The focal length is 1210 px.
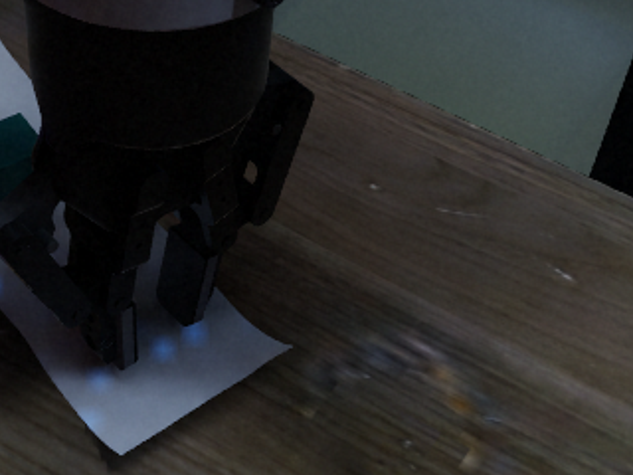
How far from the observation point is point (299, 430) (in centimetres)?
45.8

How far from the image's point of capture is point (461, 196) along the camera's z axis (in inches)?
21.66

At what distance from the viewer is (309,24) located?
6.674 feet

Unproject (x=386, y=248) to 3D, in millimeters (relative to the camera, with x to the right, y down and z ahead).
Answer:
(30, 5, 525)

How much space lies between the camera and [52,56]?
0.352 metres

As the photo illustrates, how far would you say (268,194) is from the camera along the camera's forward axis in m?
0.460

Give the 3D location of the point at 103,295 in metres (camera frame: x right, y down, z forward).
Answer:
(-0.075, 0.021, 0.426)

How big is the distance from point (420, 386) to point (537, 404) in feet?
0.150

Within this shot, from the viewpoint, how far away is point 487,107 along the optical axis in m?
1.929

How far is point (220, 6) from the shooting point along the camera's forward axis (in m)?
0.328

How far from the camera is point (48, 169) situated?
1.258 ft

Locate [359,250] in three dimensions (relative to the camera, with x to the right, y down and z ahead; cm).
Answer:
(1.8, 0.6, 52.3)

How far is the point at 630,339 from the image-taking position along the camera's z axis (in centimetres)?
50.2

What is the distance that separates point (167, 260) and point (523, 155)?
0.187 metres
